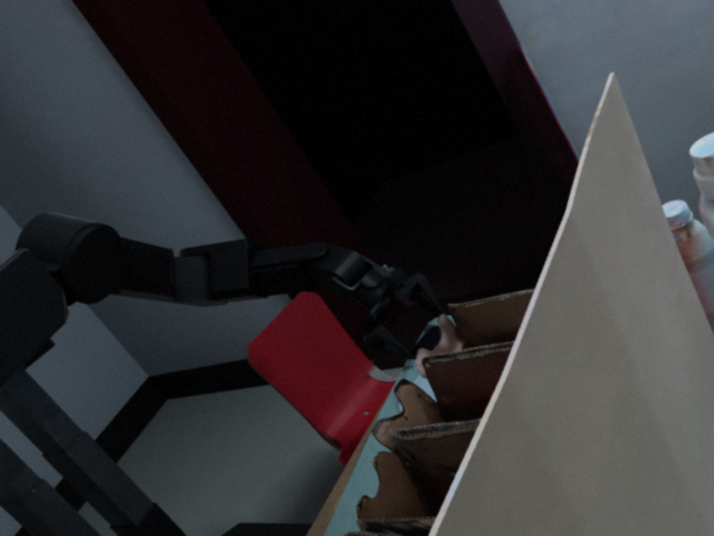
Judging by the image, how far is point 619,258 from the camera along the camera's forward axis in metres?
0.644

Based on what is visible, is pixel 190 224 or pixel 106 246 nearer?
pixel 106 246

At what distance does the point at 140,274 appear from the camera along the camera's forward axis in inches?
49.86

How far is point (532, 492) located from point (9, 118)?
2.459m

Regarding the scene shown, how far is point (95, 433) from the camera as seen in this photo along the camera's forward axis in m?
2.949

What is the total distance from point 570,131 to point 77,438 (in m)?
1.153

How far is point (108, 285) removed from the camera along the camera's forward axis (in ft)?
3.892

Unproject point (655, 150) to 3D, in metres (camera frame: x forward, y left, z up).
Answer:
(1.640, -0.621, 0.244)

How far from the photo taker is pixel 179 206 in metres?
2.416

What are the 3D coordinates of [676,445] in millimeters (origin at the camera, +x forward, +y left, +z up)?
(667, -270, -150)

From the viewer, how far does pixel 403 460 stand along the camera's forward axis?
2.922ft

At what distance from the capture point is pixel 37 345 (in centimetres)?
106.4

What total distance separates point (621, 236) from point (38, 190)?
242.0cm

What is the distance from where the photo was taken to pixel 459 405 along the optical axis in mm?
945

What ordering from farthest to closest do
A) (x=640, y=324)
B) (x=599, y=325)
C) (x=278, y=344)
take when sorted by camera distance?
(x=278, y=344)
(x=640, y=324)
(x=599, y=325)

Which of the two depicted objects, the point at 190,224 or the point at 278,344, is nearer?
the point at 278,344

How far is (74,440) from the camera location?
47.79 inches

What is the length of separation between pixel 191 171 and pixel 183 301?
91.8 centimetres

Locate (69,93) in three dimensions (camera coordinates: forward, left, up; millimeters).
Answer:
(2311, 842, 510)

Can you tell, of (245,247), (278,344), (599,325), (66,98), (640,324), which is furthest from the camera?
(66,98)

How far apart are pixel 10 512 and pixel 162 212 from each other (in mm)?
1402

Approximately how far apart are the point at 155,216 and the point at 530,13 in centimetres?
139.3
